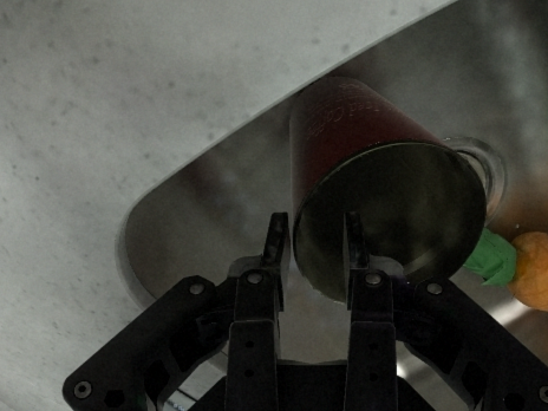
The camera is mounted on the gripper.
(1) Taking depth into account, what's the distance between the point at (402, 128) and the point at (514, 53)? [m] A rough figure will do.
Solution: It comes to 0.18 m.
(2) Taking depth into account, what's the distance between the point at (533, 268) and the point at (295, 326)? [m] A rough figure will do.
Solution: It comes to 0.22 m.
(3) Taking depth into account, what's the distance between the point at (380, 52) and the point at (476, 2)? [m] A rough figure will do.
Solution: It comes to 0.08 m.
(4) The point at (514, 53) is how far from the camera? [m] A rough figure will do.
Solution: Estimated at 0.24 m.
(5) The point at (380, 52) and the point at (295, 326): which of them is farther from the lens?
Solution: It would be the point at (295, 326).
